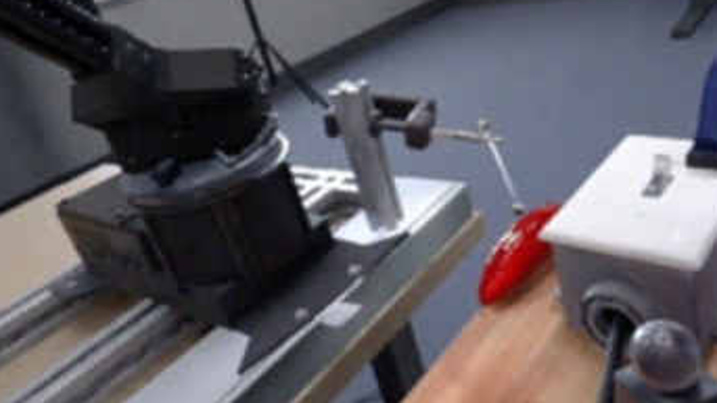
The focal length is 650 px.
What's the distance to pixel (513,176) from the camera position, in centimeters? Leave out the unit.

167.6

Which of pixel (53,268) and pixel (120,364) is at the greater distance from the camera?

pixel (53,268)

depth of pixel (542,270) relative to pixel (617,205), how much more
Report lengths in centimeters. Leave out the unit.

7.8

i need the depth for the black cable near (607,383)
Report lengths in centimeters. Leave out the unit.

27.2

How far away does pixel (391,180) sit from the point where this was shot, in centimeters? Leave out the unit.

45.6

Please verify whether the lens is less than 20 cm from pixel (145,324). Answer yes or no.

No.

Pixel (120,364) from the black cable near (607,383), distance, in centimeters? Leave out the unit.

30.7

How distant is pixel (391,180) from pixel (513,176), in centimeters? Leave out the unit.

128.1

